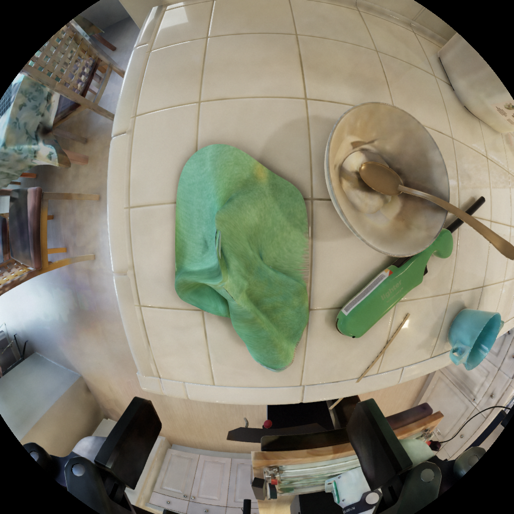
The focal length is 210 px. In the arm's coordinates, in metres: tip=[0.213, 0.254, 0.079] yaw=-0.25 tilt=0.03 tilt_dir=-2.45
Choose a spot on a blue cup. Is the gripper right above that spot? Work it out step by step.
Blue cup: pixel (474, 329)
Where the gripper would land: (256, 318)
Error right in the image ≈ 0.299 m
Error up in the image ≈ -0.048 m
Image right, in the arm's axes = (cos(yaw), sin(yaw)) = (cos(-0.25), sin(-0.25)) = (0.969, -0.247)
Image up, in the arm's axes = (-sin(yaw), cos(yaw)) = (0.247, 0.969)
Move = error right × image right + error up × image up = 0.299 × (0.969, -0.247) + (-0.048) × (0.247, 0.969) = (0.278, -0.120) m
Goal = tip + move = (0.213, 0.254) + (0.278, -0.120) = (0.491, 0.134) m
Distance to move = √(0.278² + (-0.120)²) = 0.303 m
Lined up (within 0.02 m)? 0.303 ≥ 0.02, so no
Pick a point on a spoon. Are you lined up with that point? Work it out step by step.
Spoon: pixel (368, 171)
Where the gripper would land: (256, 318)
Error right in the image ≈ 0.106 m
Error up in the image ≈ 0.127 m
Image right, in the arm's axes = (cos(yaw), sin(yaw)) = (cos(-0.25), sin(-0.25)) = (0.969, -0.247)
Image up, in the arm's axes = (-sin(yaw), cos(yaw)) = (0.247, 0.969)
Move = error right × image right + error up × image up = 0.106 × (0.969, -0.247) + 0.127 × (0.247, 0.969) = (0.134, 0.097) m
Goal = tip + move = (0.213, 0.254) + (0.134, 0.097) = (0.347, 0.351) m
Distance to move = √(0.134² + 0.097²) = 0.165 m
Lined up (within 0.02 m)? 0.165 ≥ 0.02, so no
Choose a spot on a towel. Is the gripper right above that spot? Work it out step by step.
Towel: pixel (240, 223)
Where the gripper would land: (256, 318)
Error right in the image ≈ -0.014 m
Error up in the image ≈ 0.075 m
Image right, in the arm's axes = (cos(yaw), sin(yaw)) = (cos(-0.25), sin(-0.25)) = (0.969, -0.247)
Image up, in the arm's axes = (-sin(yaw), cos(yaw)) = (0.247, 0.969)
Move = error right × image right + error up × image up = -0.014 × (0.969, -0.247) + 0.075 × (0.247, 0.969) = (0.005, 0.076) m
Goal = tip + move = (0.213, 0.254) + (0.005, 0.076) = (0.218, 0.330) m
Distance to move = √(0.005² + 0.076²) = 0.076 m
Lined up (within 0.02 m)? 0.076 ≥ 0.02, so no
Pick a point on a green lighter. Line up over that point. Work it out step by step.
Green lighter: pixel (382, 300)
Where the gripper would land: (256, 318)
Error right in the image ≈ 0.128 m
Error up in the image ≈ 0.001 m
Image right, in the arm's axes = (cos(yaw), sin(yaw)) = (cos(-0.25), sin(-0.25)) = (0.969, -0.247)
Image up, in the arm's axes = (-sin(yaw), cos(yaw)) = (0.247, 0.969)
Move = error right × image right + error up × image up = 0.128 × (0.969, -0.247) + 0.001 × (0.247, 0.969) = (0.124, -0.031) m
Goal = tip + move = (0.213, 0.254) + (0.124, -0.031) = (0.337, 0.223) m
Distance to move = √(0.124² + (-0.031)²) = 0.128 m
Lined up before moving (within 0.02 m)? 0.128 ≥ 0.02, so no
